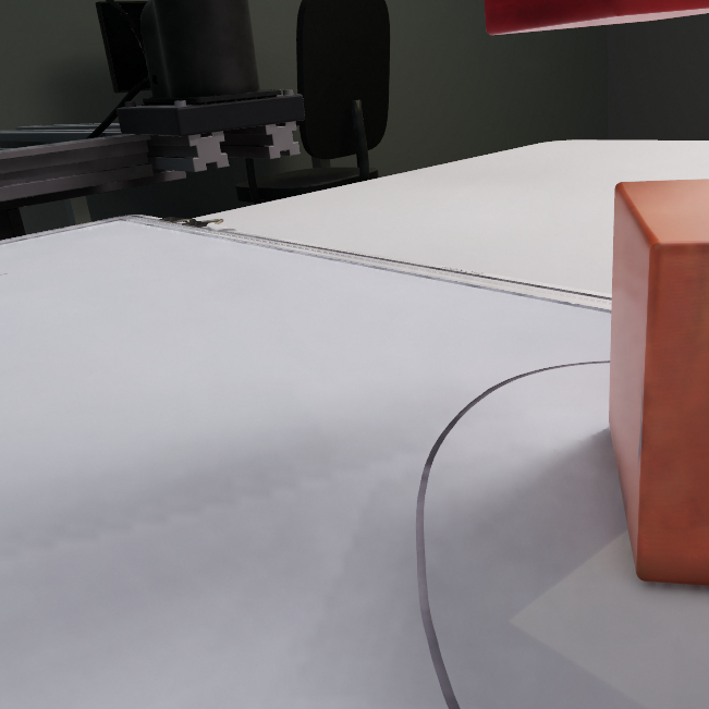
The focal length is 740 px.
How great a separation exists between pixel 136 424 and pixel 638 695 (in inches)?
4.77

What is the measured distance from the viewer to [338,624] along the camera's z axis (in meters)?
0.104

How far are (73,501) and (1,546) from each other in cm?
1.4

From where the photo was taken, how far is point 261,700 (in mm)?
94

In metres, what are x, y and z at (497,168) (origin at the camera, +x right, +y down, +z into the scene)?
(0.126, -0.163, 0.633)

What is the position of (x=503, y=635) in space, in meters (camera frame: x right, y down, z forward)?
(0.020, 0.037, 0.098)

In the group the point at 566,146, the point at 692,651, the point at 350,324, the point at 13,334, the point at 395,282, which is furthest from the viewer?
the point at 566,146

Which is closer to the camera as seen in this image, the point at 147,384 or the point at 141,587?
the point at 141,587

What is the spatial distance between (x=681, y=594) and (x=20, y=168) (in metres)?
0.580

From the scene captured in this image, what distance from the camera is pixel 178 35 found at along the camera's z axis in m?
0.562

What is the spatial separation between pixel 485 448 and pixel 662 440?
2.06 inches

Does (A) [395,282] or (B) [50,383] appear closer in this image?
(B) [50,383]

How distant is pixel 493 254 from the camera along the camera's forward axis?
1.166 ft

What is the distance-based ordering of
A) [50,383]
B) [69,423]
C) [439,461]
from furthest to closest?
[50,383], [69,423], [439,461]

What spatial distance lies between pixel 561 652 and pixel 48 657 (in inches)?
2.69

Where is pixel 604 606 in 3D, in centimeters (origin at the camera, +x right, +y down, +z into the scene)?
(3.4, 3.4, 10.1)

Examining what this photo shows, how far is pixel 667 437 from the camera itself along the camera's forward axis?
94mm

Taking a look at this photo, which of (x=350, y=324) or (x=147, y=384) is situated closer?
(x=147, y=384)

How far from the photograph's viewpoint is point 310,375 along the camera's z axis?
18.9 cm

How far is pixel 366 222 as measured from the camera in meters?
0.464

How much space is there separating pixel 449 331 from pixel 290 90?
0.460 m

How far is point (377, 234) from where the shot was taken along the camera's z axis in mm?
427

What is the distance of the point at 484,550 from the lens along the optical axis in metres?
0.115
